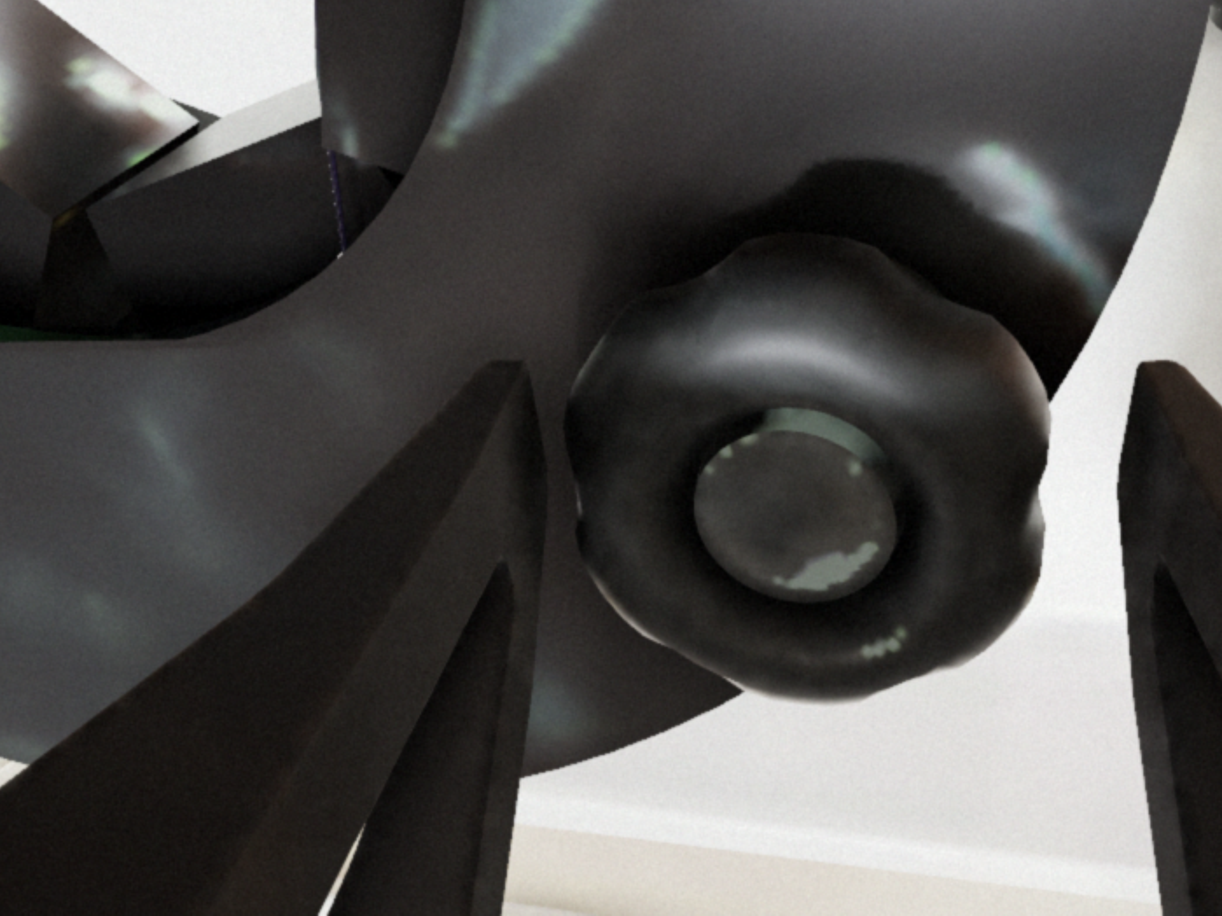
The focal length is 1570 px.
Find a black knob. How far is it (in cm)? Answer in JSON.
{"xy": [862, 437], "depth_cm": 10.8}
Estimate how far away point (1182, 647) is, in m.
0.110
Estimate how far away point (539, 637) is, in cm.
15.1
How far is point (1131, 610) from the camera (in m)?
0.118
